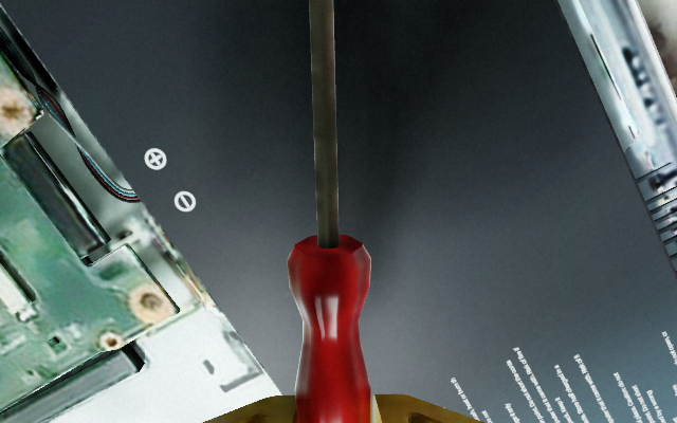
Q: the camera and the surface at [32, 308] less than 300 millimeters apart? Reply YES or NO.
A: YES
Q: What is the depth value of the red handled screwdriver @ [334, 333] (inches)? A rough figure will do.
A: 3 inches from the camera.
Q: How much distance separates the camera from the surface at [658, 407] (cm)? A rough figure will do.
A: About 13 centimeters from the camera.
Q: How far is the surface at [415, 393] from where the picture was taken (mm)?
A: Around 130 millimeters.
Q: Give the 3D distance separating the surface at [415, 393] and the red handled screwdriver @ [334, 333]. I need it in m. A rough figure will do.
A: That's roughly 0.06 meters.
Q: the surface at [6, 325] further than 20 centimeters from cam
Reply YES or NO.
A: NO
